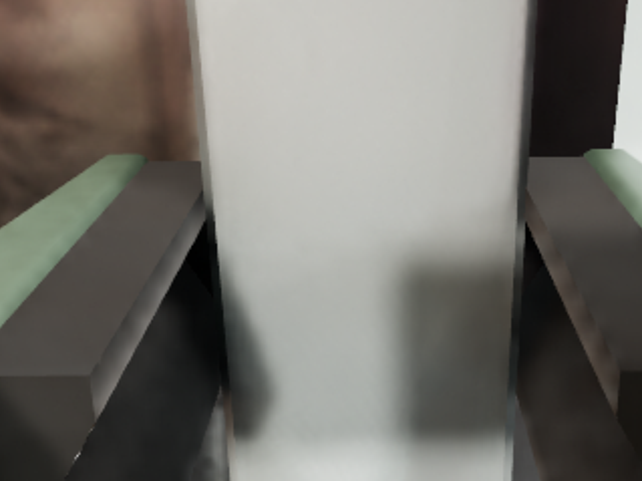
(1) Give me the range from the camera to pixel [580, 230]. Give it in millimetres.
Solution: Around 78 mm
(2) What's the depth of pixel [532, 469] in this frame (millimetres)?
Solution: Around 115 mm
(3) Work out how far pixel [530, 77] is from the camera's viewpoint. Give it in millimetres.
Solution: Around 87 mm
(4) Pixel [286, 21] — depth (millimetres)?
Solution: Around 86 mm
(5) What distance is pixel [473, 310] from the camera at (millimetres)?
Solution: Around 93 mm
(6) How much distance separates the camera from pixel [282, 11] (millimetres)?
Solution: Around 86 mm
